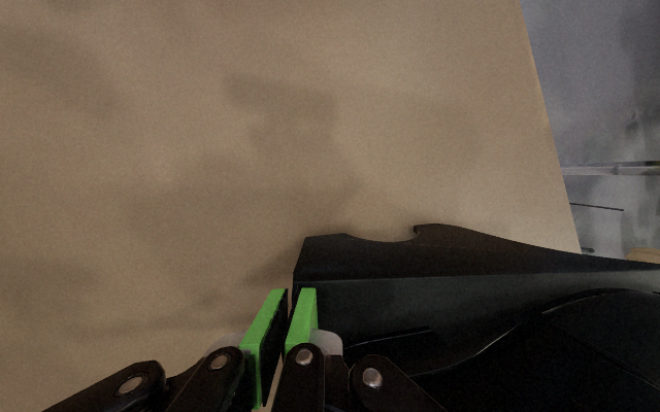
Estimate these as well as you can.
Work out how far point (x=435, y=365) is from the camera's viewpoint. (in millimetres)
Around 82 millimetres.
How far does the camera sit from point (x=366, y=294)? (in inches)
4.1 inches, roughly.
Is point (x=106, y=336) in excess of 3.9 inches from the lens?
yes
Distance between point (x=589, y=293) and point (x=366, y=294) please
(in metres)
roughly 0.122 metres
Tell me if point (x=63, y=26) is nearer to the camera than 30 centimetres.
yes
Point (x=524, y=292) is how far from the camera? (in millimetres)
Roughly 110 millimetres.
